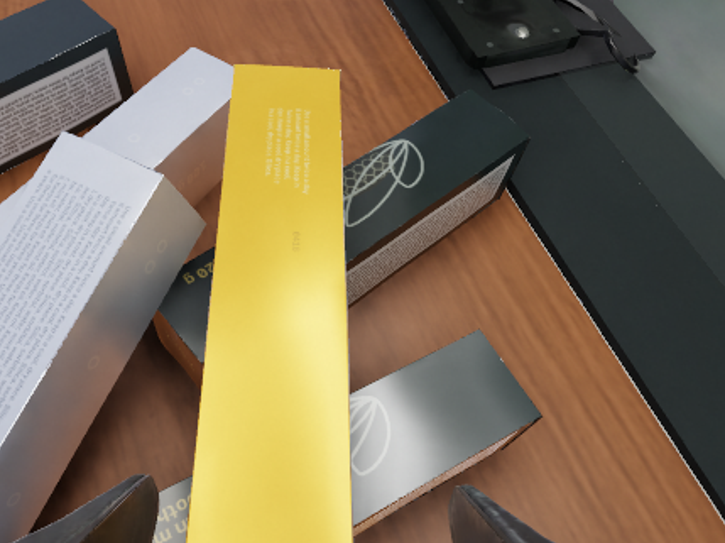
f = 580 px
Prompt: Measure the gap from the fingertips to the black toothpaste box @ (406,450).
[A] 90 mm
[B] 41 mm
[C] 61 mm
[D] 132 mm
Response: [C] 61 mm

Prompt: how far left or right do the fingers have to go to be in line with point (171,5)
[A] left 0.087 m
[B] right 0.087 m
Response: [A] left 0.087 m

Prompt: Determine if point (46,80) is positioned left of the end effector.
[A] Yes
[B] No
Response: [A] Yes

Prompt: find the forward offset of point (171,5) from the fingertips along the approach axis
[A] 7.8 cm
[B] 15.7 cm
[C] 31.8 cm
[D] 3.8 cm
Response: [C] 31.8 cm

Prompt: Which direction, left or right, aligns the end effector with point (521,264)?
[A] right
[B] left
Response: [A] right

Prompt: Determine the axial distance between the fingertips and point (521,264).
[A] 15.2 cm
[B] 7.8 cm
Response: [A] 15.2 cm

